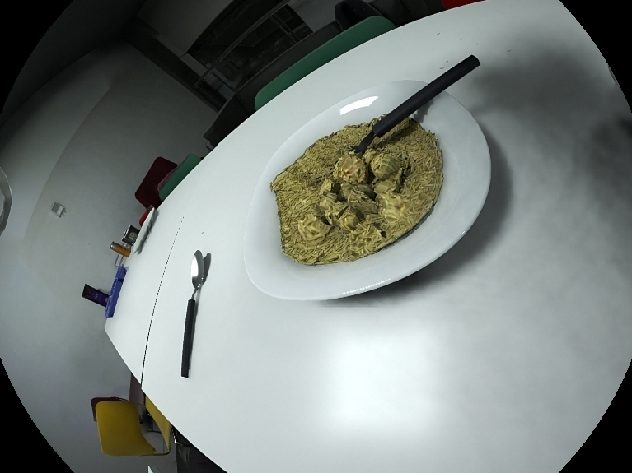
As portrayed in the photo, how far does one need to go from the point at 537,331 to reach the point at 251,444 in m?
0.230

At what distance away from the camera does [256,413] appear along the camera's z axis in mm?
158

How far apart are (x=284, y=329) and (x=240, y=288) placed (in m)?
0.089

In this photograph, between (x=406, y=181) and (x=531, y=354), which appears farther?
(x=406, y=181)

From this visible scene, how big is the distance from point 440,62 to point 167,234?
75.2 cm

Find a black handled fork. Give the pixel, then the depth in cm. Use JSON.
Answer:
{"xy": [381, 127], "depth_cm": 17.3}

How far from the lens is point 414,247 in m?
0.112

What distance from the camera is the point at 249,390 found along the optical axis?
175 mm

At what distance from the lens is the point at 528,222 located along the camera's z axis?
10.3cm

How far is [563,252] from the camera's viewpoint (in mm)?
81

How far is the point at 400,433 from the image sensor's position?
9.6 centimetres

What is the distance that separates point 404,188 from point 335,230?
6.3 centimetres

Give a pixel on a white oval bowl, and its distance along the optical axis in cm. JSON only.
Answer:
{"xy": [451, 208], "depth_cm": 10.7}

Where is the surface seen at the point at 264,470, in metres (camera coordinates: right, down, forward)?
(-0.044, 0.198, 0.123)

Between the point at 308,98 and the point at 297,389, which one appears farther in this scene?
the point at 308,98

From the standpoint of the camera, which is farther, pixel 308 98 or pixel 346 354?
pixel 308 98

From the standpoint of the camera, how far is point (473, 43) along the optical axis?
195mm

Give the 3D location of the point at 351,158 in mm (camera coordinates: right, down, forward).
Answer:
(28, -61, 173)

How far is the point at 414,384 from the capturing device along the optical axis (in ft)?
0.354

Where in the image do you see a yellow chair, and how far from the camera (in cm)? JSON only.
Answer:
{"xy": [127, 419], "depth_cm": 66.1}
